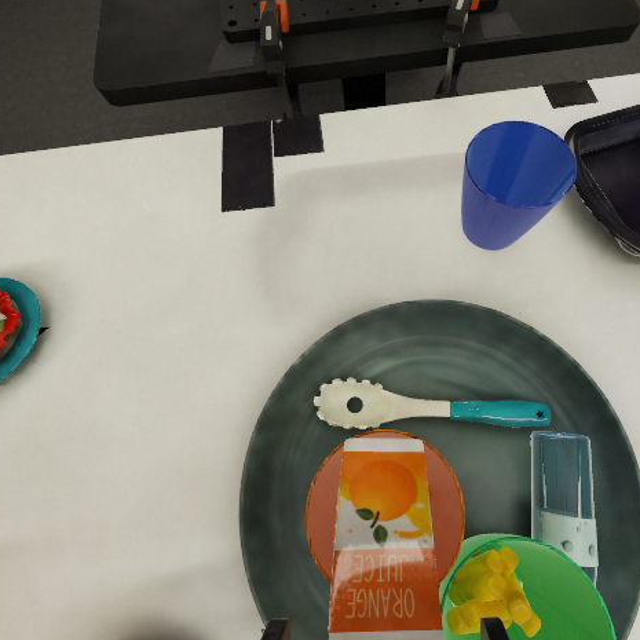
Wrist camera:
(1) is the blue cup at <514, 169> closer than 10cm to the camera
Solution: no
